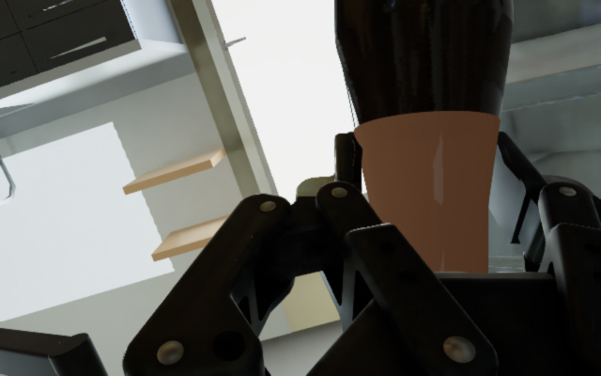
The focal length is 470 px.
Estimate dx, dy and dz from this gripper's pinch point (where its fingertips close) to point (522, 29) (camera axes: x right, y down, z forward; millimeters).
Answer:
(145, -121, 226)

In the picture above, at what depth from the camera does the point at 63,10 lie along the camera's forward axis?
170.7cm

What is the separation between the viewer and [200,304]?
9.1 cm

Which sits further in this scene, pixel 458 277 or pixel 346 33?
pixel 346 33

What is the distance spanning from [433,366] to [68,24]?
195.9cm

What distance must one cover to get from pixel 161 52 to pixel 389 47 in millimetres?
1996

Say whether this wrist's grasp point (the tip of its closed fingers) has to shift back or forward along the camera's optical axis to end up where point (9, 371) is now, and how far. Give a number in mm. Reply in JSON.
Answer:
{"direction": "forward", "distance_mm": 280}

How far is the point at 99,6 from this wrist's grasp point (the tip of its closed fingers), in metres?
1.823

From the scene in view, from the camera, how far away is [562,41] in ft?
1.010

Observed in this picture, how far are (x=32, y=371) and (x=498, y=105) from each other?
447 mm

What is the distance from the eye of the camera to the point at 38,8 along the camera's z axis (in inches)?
67.27

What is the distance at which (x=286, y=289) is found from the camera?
127mm

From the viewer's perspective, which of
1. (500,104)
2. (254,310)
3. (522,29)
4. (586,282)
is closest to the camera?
(586,282)

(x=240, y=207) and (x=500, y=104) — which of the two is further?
(x=500, y=104)

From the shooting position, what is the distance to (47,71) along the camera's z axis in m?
1.742

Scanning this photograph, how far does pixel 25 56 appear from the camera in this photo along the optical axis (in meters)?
1.754

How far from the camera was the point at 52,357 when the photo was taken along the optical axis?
380mm

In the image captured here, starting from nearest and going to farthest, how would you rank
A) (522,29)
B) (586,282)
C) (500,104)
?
1. (586,282)
2. (500,104)
3. (522,29)

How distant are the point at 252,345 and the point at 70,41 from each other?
193.2cm

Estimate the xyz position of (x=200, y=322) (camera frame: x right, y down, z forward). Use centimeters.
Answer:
(-1.8, 2.5, 8.7)

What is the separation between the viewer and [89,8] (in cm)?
170.2

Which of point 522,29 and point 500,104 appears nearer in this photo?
point 500,104

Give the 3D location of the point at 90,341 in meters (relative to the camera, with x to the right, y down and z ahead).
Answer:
(-0.175, 0.128, 0.396)

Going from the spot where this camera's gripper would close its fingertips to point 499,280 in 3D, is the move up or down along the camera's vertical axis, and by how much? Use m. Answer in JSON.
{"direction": "down", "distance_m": 0.031}

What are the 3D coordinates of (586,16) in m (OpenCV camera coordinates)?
(0.219, -0.131, 0.362)

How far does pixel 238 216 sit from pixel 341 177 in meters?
0.036

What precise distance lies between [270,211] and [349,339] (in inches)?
1.64
